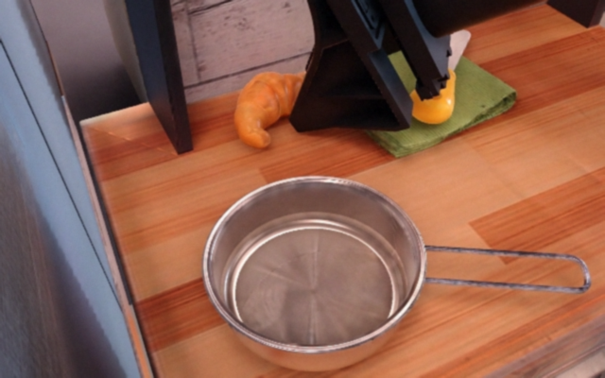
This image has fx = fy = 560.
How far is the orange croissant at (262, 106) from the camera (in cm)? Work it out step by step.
Physical span ~ 3.3 cm
Edge pixels: (239, 97), (286, 116)
Span in pixels = sqrt((286 - 239)**2 + (116 - 97)**2) = 51 px
Distance = focal length * physical span / span in pixels = 560 * 3.3 / 51 = 36.2 cm
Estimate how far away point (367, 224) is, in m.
0.285
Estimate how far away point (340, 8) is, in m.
0.247
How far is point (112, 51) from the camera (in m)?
1.407
